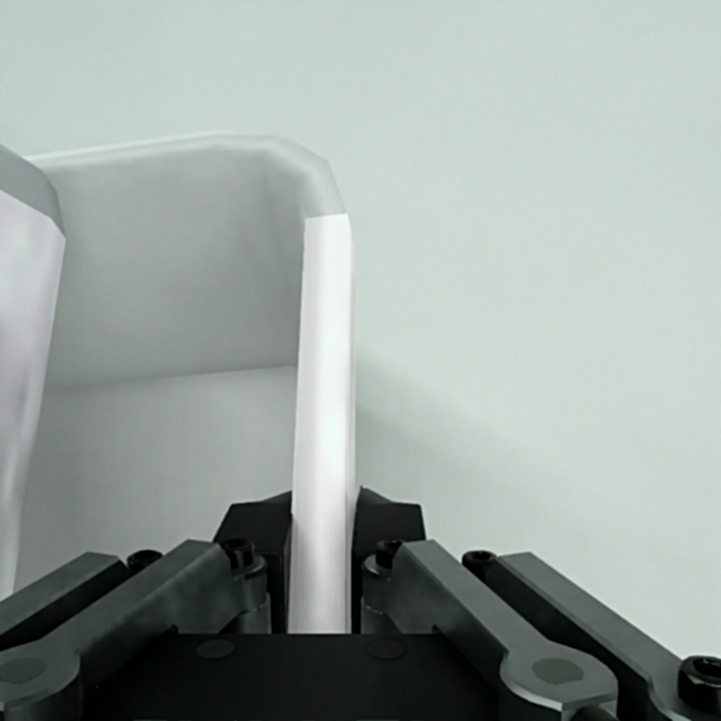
Query: What depth would a depth sensor at the camera report for the point at column 55, row 250 in centimeters? Round it. Say it as you would aloud.
Result: Nineteen centimetres
Query: what depth is the point at column 38, row 272 at
I need it in centimeters. Round it. Say it as you would aloud.
Result: Eighteen centimetres
Query: Camera-to-point at column 299, row 69 range in centimeters? Round it. Say it as you would aloud.
Result: Thirty-six centimetres
Query: Can you tell how far the point at column 350, row 437 is from the camera in centimeters? Round it. Say it as you would aloud.
Result: Sixteen centimetres
Query: what depth is the point at column 326, row 621 at
I need it in centimeters. Round it. Say it as you would aloud.
Result: Thirteen centimetres
